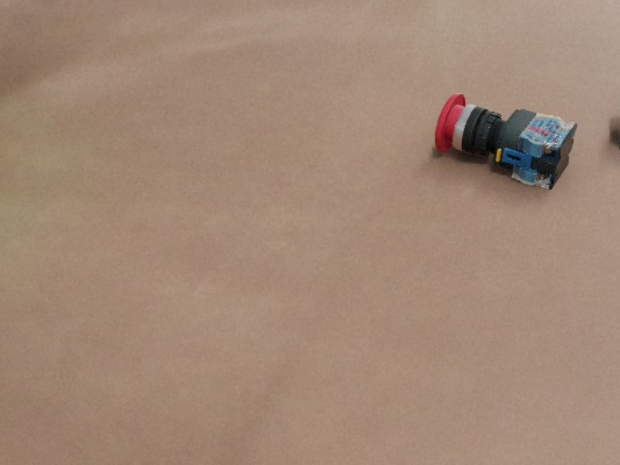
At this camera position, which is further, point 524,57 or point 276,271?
point 524,57

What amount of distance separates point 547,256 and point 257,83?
0.28m

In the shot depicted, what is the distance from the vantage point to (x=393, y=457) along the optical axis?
0.34 metres

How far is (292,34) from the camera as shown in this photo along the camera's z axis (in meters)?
0.70

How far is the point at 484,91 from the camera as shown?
60.2 centimetres

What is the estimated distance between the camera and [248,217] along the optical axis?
488 mm

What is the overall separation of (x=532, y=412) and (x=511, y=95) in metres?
0.30

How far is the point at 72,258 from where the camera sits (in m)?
0.47

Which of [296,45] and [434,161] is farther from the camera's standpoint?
[296,45]

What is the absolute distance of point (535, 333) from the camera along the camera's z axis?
39.7cm

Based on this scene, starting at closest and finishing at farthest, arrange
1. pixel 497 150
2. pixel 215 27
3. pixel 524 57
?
pixel 497 150 → pixel 524 57 → pixel 215 27

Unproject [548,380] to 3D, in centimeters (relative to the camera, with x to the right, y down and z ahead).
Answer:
(10.7, 6.6, 37.2)

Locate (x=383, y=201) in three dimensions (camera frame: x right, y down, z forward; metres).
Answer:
(0.043, -0.018, 0.494)

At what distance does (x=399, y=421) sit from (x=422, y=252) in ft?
0.39

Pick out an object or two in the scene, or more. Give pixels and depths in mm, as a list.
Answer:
- button (529, 142): 484 mm

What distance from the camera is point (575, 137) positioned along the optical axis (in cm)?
54.3

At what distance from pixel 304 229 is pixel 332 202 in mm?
31

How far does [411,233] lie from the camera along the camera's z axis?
1.533 feet
